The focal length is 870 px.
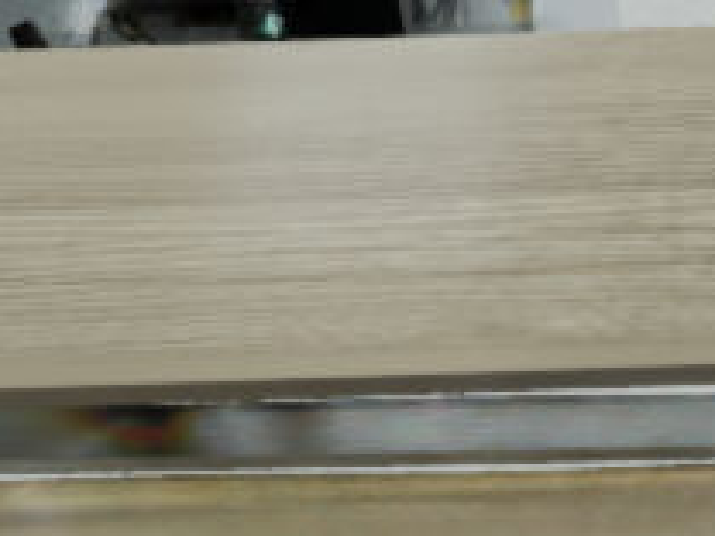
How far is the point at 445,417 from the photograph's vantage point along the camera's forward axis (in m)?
0.448

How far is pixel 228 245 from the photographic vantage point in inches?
14.42

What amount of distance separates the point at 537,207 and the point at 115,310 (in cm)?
16.7

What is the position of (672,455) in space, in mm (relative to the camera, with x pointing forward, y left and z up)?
(420, -161, -96)

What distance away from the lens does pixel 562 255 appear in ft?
1.088

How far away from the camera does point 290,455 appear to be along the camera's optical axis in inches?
17.94

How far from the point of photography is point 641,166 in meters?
0.350

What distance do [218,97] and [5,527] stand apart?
23.6cm

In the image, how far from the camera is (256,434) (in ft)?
1.528

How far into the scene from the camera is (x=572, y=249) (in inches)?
13.09

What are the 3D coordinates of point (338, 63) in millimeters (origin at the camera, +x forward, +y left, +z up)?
(418, 5, 92)

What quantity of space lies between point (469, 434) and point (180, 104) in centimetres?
20.5

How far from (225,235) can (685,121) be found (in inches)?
7.75

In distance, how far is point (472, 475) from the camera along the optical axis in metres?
0.426

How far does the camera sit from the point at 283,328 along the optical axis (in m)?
0.337

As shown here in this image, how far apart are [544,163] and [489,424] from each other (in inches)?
5.83

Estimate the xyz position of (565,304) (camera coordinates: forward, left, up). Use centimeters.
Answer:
(31.8, -7.8, -1.3)
